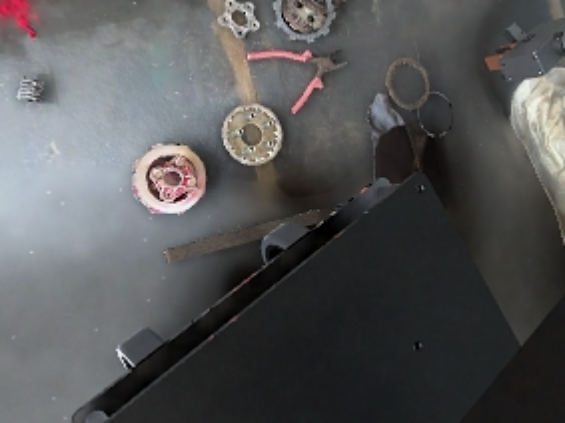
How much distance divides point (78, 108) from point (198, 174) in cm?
20.1

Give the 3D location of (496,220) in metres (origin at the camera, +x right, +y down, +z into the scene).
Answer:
(0.473, 0.022, 1.336)

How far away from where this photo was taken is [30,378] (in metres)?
0.977

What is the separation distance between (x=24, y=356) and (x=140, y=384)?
300 mm

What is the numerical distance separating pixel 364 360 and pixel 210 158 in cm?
47.1

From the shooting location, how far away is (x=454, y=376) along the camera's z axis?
808mm

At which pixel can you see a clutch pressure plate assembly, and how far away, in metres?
[168,166], 1.006 metres

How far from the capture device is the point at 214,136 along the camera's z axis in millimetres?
1086

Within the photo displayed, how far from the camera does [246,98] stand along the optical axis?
3.641 feet

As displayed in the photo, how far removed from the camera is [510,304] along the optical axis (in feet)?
4.402

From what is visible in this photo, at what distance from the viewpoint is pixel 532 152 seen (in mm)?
1286

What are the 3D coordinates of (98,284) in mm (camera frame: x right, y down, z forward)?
(-260, 100, 1012)

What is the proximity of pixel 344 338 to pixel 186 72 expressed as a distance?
1.801 ft

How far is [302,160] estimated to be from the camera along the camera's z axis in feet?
3.773

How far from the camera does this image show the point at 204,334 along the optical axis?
0.775 meters
